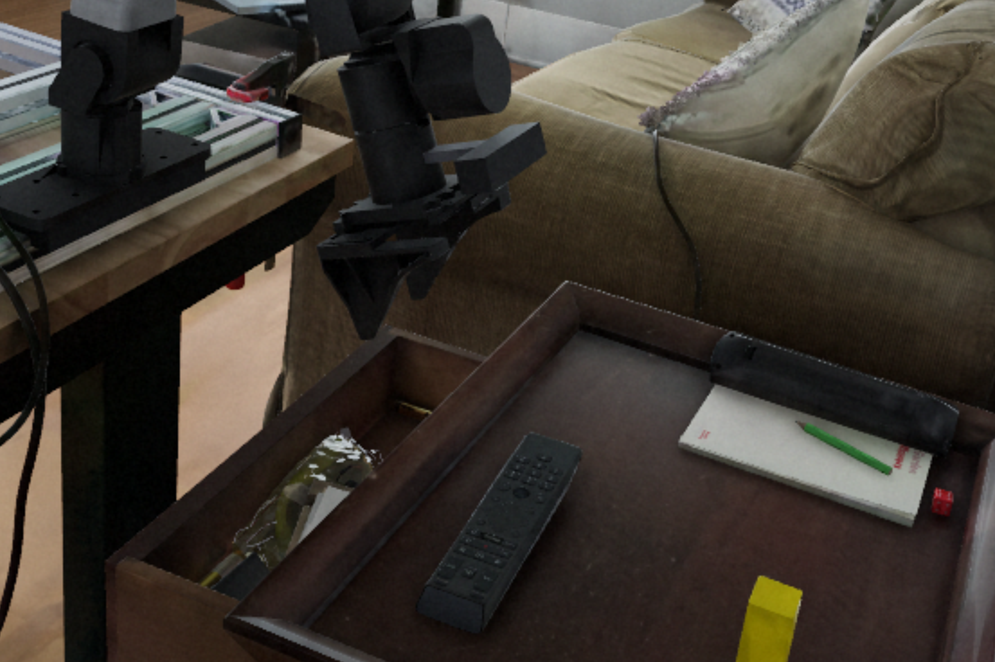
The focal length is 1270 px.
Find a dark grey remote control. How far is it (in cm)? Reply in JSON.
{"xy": [456, 581], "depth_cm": 80.9}
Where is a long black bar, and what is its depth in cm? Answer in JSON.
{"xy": [808, 396], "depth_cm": 106.6}
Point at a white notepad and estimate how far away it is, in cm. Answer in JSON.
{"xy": [778, 445], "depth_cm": 102.3}
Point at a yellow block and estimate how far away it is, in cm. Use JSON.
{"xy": [783, 605], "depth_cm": 73.8}
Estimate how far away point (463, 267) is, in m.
1.514
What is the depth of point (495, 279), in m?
1.509
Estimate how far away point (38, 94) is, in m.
1.259
